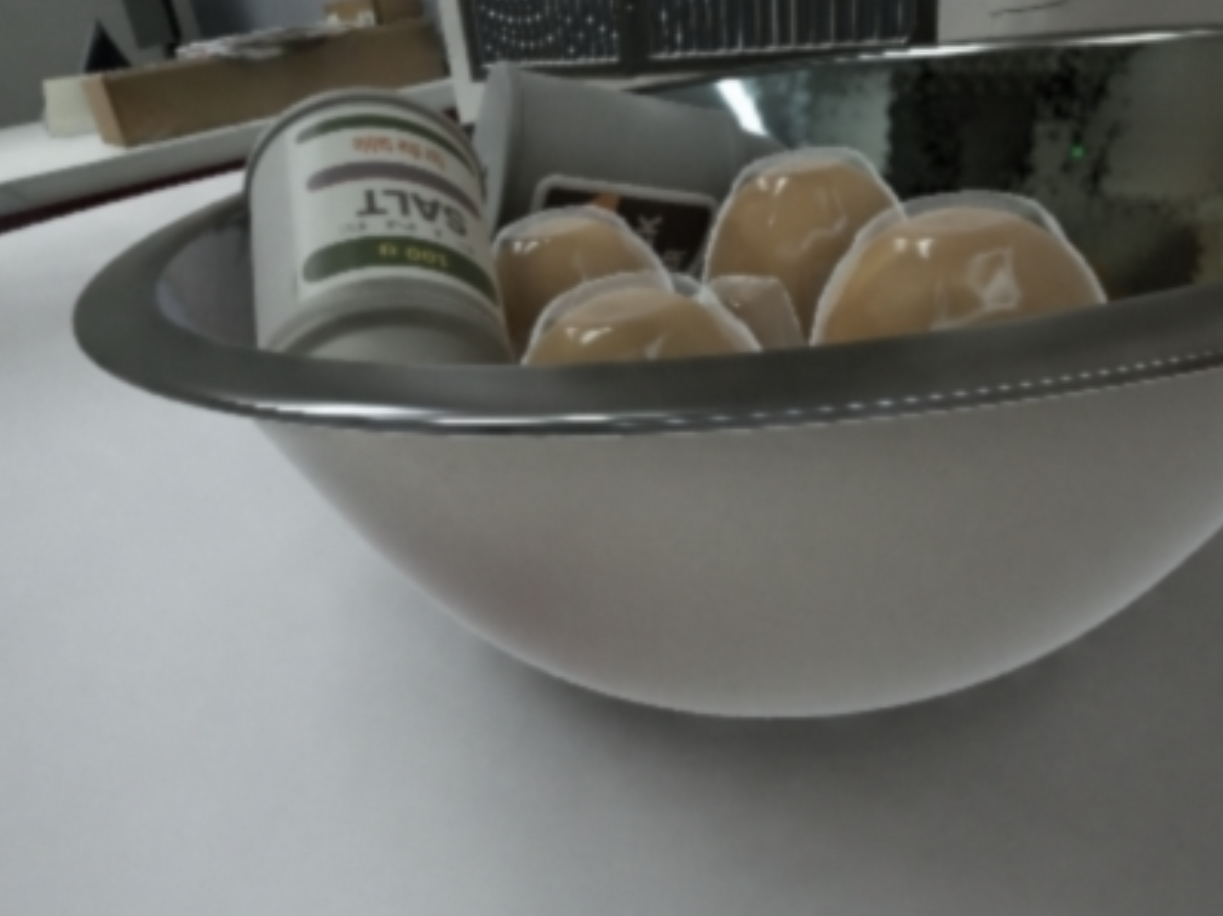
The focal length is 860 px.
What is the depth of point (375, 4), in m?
1.182
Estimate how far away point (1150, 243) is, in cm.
15.4
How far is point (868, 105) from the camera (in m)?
0.201
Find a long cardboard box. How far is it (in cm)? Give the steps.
Pixel: (271, 68)
Edges: (92, 115), (440, 52)
Span in the image = √((440 - 92)² + (115 - 52)²) = 354 px
True span ≈ 46.2 cm
Distance from the camera = focal length · true span / span in the image = 860 · 46.2 / 354 = 112.2 cm
